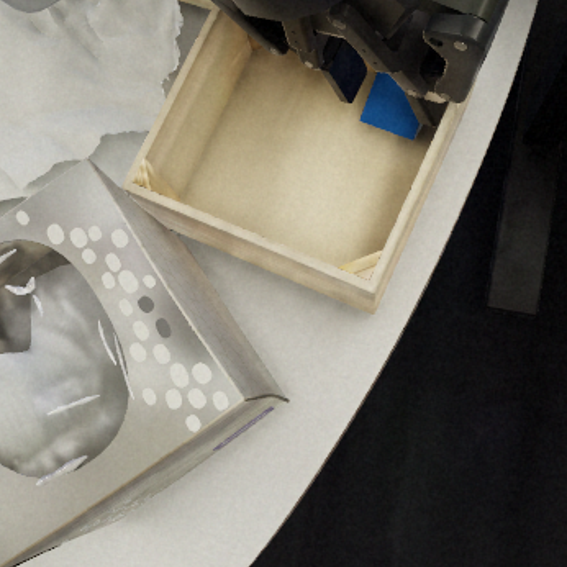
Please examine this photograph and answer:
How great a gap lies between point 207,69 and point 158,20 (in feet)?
0.166

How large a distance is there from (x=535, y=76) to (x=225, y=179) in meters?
0.856

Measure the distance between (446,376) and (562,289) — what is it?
23.2 cm

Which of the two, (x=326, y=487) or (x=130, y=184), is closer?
(x=130, y=184)

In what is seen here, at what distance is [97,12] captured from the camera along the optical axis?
378mm

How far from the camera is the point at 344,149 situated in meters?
0.368

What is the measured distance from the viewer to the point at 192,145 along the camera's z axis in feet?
1.190

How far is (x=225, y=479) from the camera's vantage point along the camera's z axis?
0.344 m

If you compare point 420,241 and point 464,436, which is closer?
point 420,241

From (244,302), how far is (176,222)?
5.8 centimetres

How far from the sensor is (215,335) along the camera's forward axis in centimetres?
25.1

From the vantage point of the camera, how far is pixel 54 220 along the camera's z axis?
24.2 cm

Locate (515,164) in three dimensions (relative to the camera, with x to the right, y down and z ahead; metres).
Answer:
(0.359, -0.184, 1.035)

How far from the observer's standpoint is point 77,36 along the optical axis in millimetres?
391

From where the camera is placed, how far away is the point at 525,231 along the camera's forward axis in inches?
39.81

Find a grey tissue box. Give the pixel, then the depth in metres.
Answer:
(9,389), 0.232 metres

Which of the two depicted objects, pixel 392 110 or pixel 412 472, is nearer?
pixel 392 110

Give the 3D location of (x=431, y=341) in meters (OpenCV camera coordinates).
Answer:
(0.241, 0.095, 1.082)
